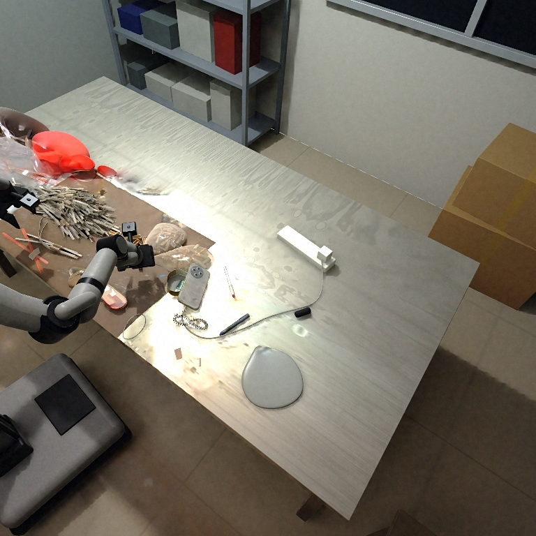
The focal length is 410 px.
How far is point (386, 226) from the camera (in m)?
1.582
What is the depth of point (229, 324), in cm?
127.9
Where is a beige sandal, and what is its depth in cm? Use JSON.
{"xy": [113, 296], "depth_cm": 129.2}
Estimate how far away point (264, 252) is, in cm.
146.5
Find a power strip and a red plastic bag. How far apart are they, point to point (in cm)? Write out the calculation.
Power strip: at (311, 252), depth ≈ 144.1 cm
Red plastic bag: at (60, 162), depth ≈ 162.0 cm
Gap across the image ≈ 104.1 cm
Depth gap = 162.0 - 144.1 = 17.9 cm
Distance = √(gap across the image² + depth gap²) = √(104.1² + 17.9²) = 105.6 cm
